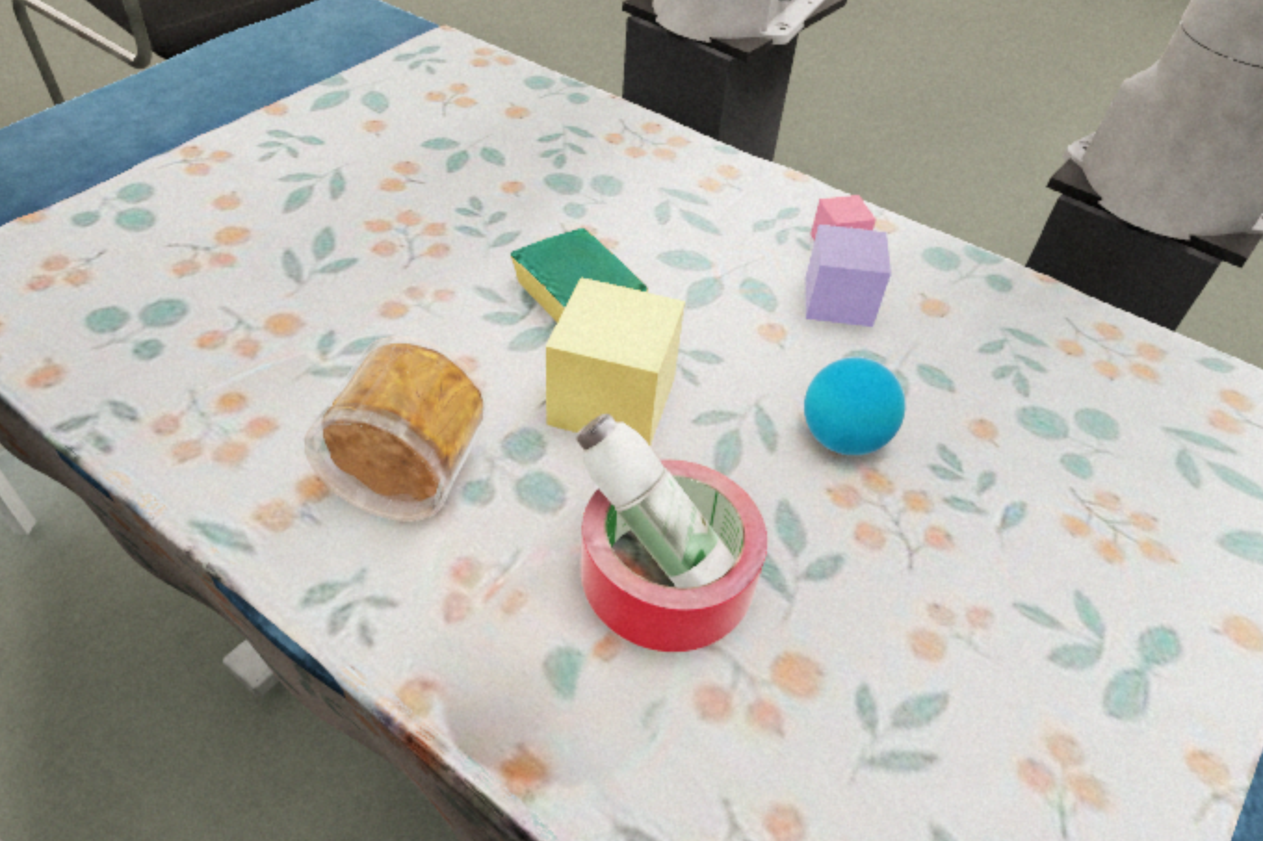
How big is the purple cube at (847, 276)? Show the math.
Actual size ≈ 6.9 cm
Edge pixels: (842, 322), (853, 228)
Size in pixels = sqrt((853 - 842)^2 + (322 - 228)^2) = 95 px
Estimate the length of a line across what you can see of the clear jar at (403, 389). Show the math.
Actual size ≈ 8.0 cm
Edge pixels: (354, 363), (478, 430)
Size in pixels = sqrt((478 - 354)^2 + (430 - 363)^2) = 141 px
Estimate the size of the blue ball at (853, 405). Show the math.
Actual size ≈ 6.1 cm
Edge pixels: (804, 405), (905, 405)
Size in pixels = 905 - 804 = 101 px
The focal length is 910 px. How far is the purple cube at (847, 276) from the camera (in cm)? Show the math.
Depth = focal length * actual size / size in pixels = 910 * 6.9 / 95 = 66.1 cm
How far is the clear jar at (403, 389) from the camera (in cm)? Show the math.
Depth = focal length * actual size / size in pixels = 910 * 8.0 / 141 = 51.6 cm
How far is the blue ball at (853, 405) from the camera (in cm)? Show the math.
Depth = focal length * actual size / size in pixels = 910 * 6.1 / 101 = 55.0 cm
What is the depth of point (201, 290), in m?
0.670
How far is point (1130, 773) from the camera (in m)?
0.461
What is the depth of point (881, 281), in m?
0.647
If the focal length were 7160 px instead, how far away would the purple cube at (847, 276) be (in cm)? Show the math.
Depth = focal length * actual size / size in pixels = 7160 * 6.9 / 95 = 520.0 cm
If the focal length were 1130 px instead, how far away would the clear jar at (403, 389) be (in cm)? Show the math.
Depth = focal length * actual size / size in pixels = 1130 * 8.0 / 141 = 64.1 cm
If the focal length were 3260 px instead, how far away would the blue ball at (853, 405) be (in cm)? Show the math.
Depth = focal length * actual size / size in pixels = 3260 * 6.1 / 101 = 196.9 cm
